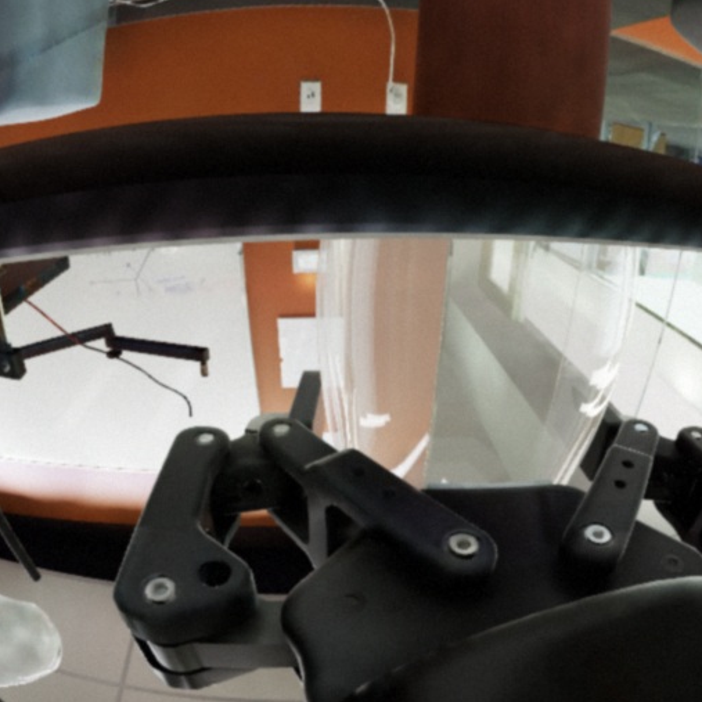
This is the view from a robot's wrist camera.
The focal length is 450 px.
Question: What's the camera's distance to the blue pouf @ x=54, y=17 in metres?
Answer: about 0.838 meters

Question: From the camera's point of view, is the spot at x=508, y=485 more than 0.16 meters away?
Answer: nope

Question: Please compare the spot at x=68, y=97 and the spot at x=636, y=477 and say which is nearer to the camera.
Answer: the spot at x=636, y=477

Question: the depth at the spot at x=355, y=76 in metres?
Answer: about 1.407 meters

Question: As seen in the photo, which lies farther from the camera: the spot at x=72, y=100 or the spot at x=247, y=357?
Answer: the spot at x=247, y=357

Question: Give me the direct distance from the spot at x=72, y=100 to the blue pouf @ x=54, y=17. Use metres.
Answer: about 0.272 meters

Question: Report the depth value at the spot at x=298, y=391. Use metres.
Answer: about 0.138 meters

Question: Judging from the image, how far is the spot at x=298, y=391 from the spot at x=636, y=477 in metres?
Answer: about 0.097 meters

